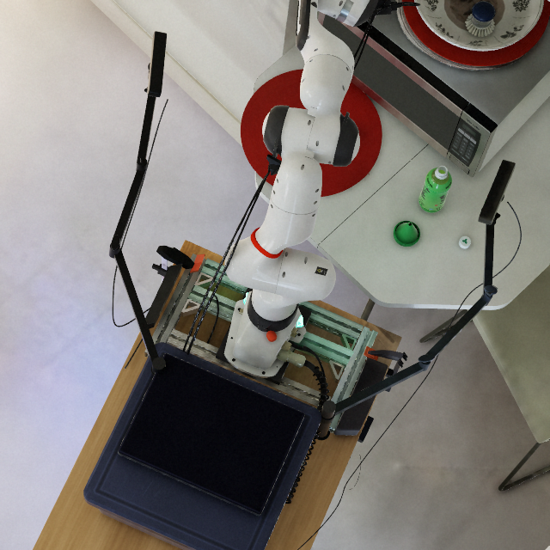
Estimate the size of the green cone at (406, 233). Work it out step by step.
True span ~ 7.2 cm
Edge pixels: (392, 233), (420, 233)
Span in pixels = 420 - 392 = 28 px
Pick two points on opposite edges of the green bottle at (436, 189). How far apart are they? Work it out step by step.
True span ~ 6.4 cm
Edge pixels: (423, 184), (447, 193)
Span in pixels = sqrt((447 - 423)**2 + (193 - 184)**2) = 26 px
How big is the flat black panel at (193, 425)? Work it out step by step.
True span ~ 35.9 cm
Edge pixels: (140, 402), (282, 465)
Span in pixels = sqrt((282 - 140)**2 + (465 - 402)**2) = 155 px
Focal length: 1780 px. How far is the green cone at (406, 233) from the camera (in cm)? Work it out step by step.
Distance = focal length * true span / span in pixels = 1780 * 7.2 / 28 = 457.7 cm
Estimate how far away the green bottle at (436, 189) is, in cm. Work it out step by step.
Distance = focal length * true span / span in pixels = 1780 * 6.4 / 26 = 438.2 cm
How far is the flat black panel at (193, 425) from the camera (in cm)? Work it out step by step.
Distance = focal length * true span / span in pixels = 1780 * 35.9 / 155 = 412.3 cm
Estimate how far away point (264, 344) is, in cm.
429.3
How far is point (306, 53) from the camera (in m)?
4.017
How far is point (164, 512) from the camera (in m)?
4.075
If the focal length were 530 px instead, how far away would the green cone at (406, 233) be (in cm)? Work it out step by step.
Distance = focal length * true span / span in pixels = 530 * 7.2 / 28 = 136.3 cm
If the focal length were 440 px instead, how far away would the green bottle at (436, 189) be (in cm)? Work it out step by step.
Distance = focal length * true span / span in pixels = 440 * 6.4 / 26 = 108.3 cm
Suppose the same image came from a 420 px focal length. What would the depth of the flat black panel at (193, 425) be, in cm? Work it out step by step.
Distance = focal length * true span / span in pixels = 420 * 35.9 / 155 = 97.3 cm
